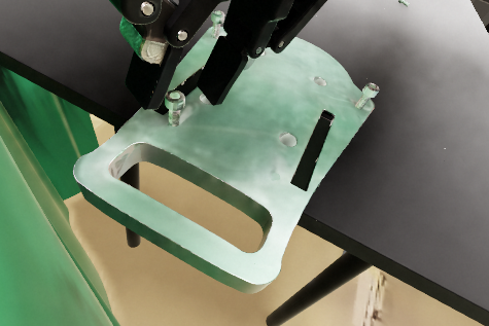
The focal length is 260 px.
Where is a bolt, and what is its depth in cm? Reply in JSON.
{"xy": [174, 97], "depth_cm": 16.9}
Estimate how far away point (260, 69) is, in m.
0.252
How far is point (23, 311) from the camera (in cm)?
11.2
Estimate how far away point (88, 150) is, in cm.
88.2
